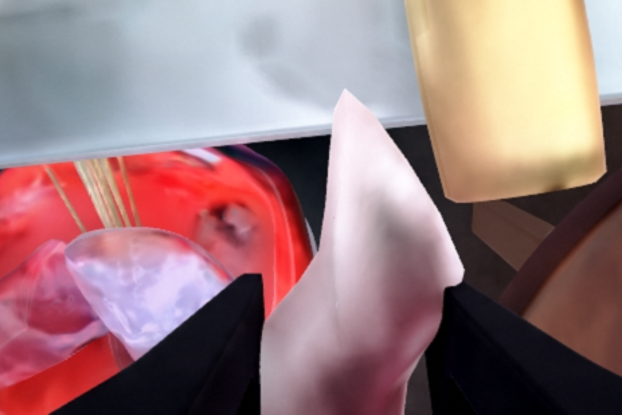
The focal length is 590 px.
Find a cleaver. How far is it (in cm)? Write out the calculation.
Position in the image: (474, 71)
Endpoints: (415, 70), (592, 43)
Size in pixels = sqrt((592 - 415)^2 + (70 - 43)^2) = 179 px
Actual size: about 3.1 cm
Depth = focal length * actual size / size in pixels = 590 * 3.1 / 179 = 10.2 cm
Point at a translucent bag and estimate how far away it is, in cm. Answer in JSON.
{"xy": [11, 339], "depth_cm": 41.1}
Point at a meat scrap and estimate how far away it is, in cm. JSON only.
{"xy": [367, 284], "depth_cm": 7.4}
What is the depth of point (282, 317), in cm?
8.1
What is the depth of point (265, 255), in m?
0.502
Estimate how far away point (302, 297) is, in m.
0.080
